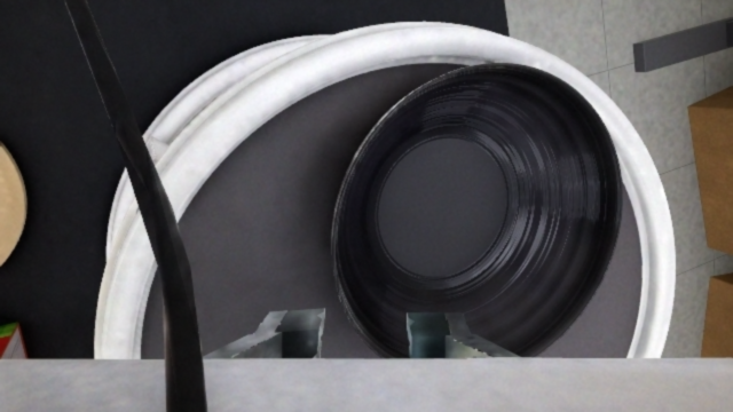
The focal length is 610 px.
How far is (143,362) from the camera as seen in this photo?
0.453ft

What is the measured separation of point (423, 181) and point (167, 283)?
19.4 centimetres

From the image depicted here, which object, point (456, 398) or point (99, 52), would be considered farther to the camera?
point (99, 52)

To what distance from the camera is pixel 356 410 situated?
118 mm

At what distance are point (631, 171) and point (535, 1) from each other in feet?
3.802

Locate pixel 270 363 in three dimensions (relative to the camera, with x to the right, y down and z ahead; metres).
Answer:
(-0.021, 0.035, 0.137)

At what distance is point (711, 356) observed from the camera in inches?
69.78

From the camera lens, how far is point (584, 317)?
0.347 meters

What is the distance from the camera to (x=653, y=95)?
1.550 metres

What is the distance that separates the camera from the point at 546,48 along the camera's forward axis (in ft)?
4.629

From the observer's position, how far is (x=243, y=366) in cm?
13.5

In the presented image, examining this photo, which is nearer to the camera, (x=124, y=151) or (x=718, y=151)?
(x=124, y=151)

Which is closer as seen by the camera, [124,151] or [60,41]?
[124,151]

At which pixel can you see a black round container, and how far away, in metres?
(540,182), 0.303 metres

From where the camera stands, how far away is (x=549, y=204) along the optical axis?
304mm

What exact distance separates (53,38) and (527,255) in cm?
31.0

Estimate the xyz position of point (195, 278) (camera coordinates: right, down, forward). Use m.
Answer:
(-0.073, 0.031, 0.262)
